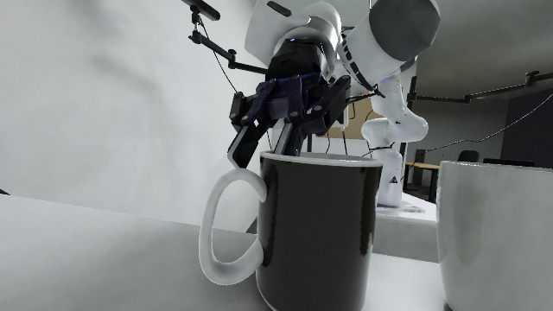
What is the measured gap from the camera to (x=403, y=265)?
165mm

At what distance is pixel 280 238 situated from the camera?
0.104 metres

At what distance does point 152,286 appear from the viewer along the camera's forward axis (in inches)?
4.93

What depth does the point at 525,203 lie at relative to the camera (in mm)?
85

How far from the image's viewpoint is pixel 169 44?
0.752m

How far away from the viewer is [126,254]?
0.514 feet

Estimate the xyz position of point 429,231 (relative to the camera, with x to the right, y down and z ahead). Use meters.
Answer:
(0.378, 0.189, 0.429)

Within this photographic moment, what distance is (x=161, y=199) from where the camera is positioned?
0.767 meters

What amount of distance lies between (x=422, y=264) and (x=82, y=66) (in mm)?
817

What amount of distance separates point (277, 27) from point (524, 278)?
285mm

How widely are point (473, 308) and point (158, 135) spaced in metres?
0.896

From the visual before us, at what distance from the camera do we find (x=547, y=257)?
0.082m

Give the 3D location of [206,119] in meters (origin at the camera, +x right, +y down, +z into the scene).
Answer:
(-0.427, -0.220, 1.064)

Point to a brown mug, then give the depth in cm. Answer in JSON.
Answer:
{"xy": [341, 192], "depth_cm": 9.3}

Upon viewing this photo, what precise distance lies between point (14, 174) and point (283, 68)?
621 millimetres

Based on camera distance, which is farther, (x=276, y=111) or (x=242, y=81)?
(x=242, y=81)

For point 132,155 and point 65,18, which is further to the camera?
point 132,155

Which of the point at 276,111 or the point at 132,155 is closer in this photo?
the point at 276,111
